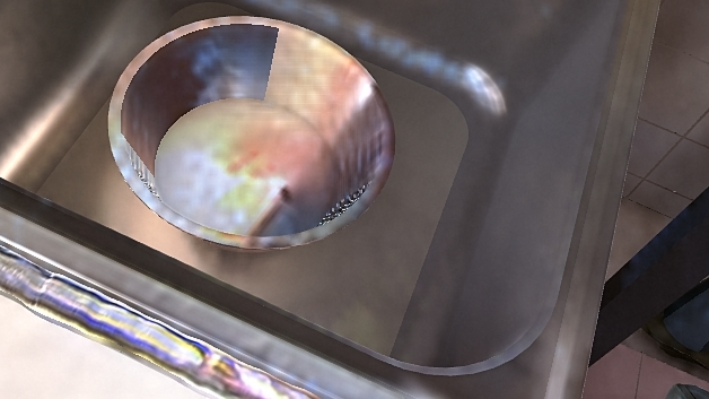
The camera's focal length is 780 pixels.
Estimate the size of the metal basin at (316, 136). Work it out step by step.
Actual size ≈ 19.4 cm
Edges: (108, 134), (395, 134)
Size in the image = 395 − 108 = 287 px
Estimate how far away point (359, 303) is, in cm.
53.6
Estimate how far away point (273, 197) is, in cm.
57.2
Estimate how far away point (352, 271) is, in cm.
55.0
